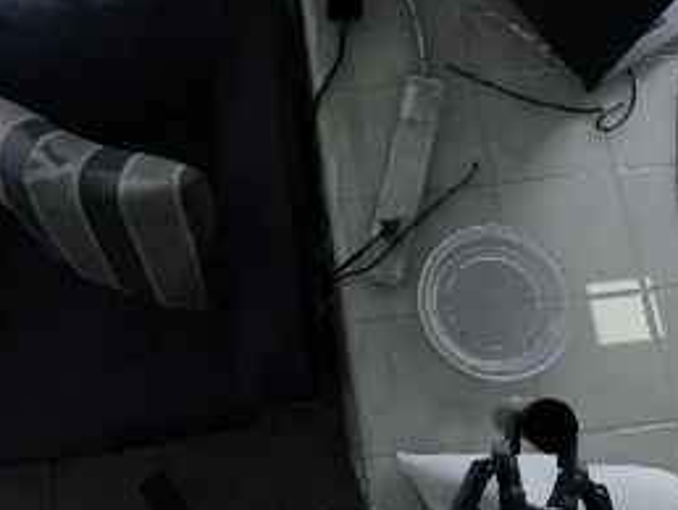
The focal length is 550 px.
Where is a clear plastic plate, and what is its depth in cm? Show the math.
Location: (519, 327)
Opposite edges: (439, 244), (554, 360)
Apparent span = √((554 − 439)² + (360 − 244)²) = 163 px
Real span ≈ 18.6 cm
Depth = focal length × real span / apparent span = 550 × 18.6 / 163 = 62.8 cm
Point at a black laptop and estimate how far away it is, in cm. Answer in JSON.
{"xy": [610, 3], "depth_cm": 59.6}
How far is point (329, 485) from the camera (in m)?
1.495
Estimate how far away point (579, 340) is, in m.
0.648
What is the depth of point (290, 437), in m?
1.523
